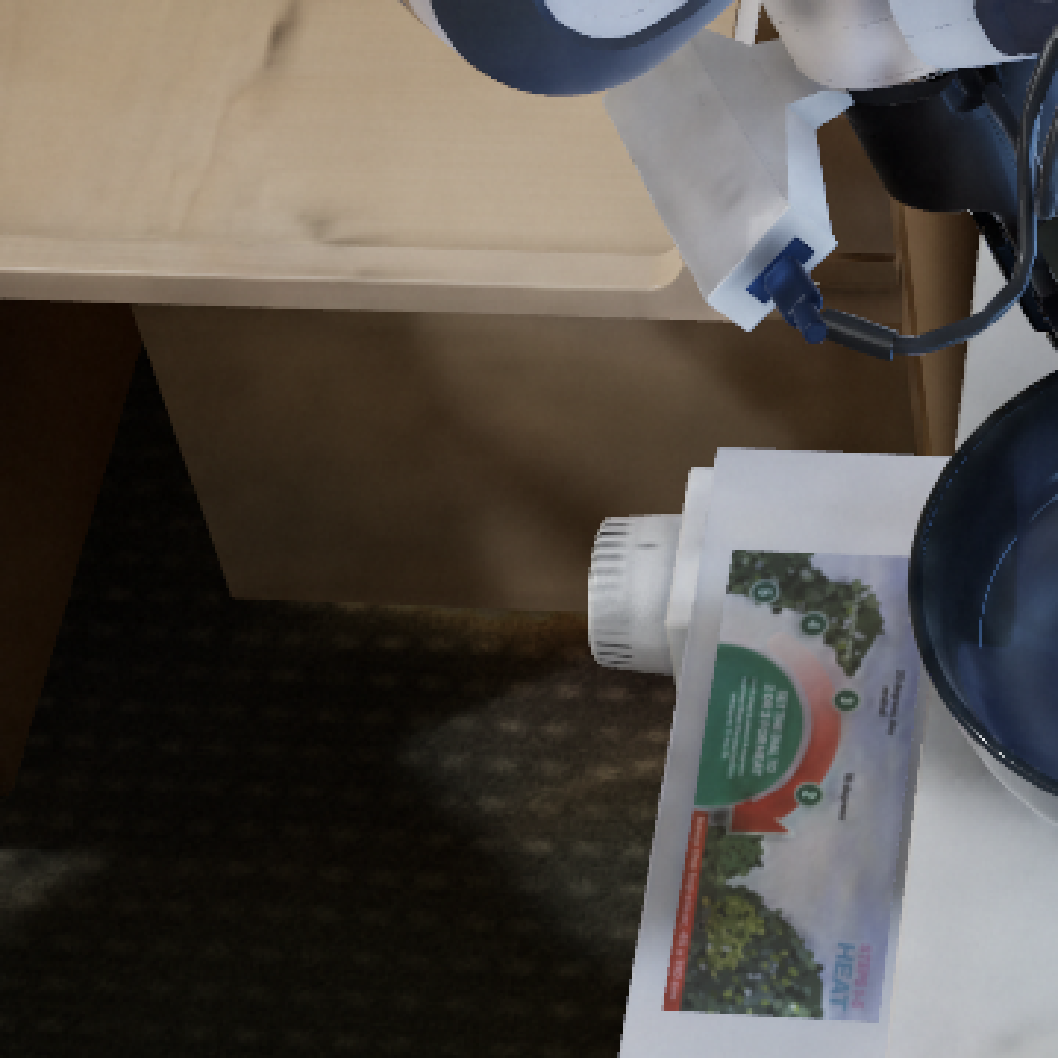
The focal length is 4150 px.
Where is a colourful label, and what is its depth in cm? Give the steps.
Pixel: (830, 833)
Endpoints: (699, 773), (904, 797)
Apparent span = sqrt((904 - 699)**2 + (797 - 773)**2) = 206 px
Actual span ~ 7.7 cm
Depth = focal length * actual span / apparent span = 4150 * 7.7 / 206 = 155.1 cm
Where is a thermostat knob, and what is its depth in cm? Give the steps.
Pixel: (618, 595)
Endpoints: (627, 669), (636, 517)
Apparent span = sqrt((636 - 627)**2 + (669 - 517)**2) = 152 px
Actual span ~ 6.0 cm
Depth = focal length * actual span / apparent span = 4150 * 6.0 / 152 = 163.8 cm
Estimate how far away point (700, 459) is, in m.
2.120
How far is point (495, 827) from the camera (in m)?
2.244
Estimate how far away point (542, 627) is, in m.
2.322
